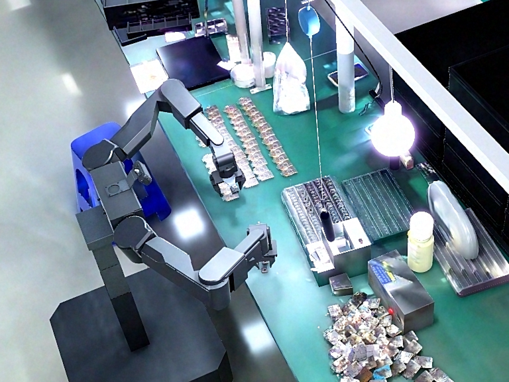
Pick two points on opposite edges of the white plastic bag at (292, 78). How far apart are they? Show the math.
Physical size ≈ 12.7 cm
Endpoints: (273, 78), (306, 78)
Size in pixels = 306 − 273 = 33 px
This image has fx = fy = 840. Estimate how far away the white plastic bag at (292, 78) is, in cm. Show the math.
Depth = focal length × physical size ÷ size in pixels = 840 × 12.7 ÷ 33 = 323.3 cm
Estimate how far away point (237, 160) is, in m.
3.261
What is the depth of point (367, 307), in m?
2.720
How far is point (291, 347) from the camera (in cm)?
265.9
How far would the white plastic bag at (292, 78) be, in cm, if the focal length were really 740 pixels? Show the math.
Depth = focal length × physical size ÷ size in pixels = 740 × 12.7 ÷ 33 = 284.8 cm
